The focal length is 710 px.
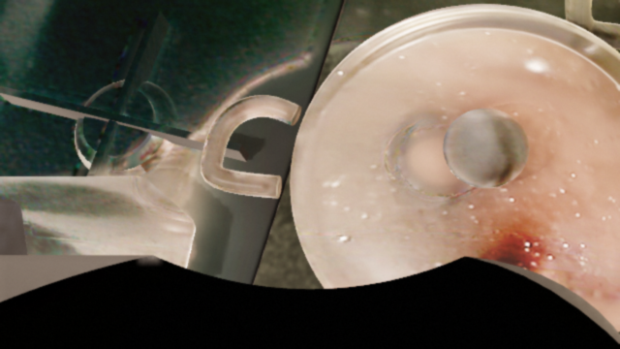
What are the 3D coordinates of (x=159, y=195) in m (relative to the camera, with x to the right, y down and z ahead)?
(-0.112, 0.015, 0.530)

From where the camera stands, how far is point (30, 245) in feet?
1.746

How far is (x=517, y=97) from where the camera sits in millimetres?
418

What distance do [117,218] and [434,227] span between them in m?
0.247

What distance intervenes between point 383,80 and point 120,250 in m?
0.229

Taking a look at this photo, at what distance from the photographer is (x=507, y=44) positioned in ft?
1.446

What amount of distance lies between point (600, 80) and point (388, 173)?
139 mm

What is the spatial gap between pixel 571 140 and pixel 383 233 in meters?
0.119

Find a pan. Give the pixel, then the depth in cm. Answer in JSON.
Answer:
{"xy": [232, 117], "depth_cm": 46.7}

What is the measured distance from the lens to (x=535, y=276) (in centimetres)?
1.7

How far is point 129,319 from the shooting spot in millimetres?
18

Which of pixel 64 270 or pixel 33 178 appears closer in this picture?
pixel 64 270

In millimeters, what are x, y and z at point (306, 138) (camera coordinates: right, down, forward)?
(-2, -23, 448)

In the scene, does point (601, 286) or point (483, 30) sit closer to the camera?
point (601, 286)

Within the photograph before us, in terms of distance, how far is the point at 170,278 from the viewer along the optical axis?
1.8cm

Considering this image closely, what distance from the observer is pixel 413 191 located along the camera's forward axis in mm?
409

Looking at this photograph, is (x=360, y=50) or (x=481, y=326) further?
(x=360, y=50)

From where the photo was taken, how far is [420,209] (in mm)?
406
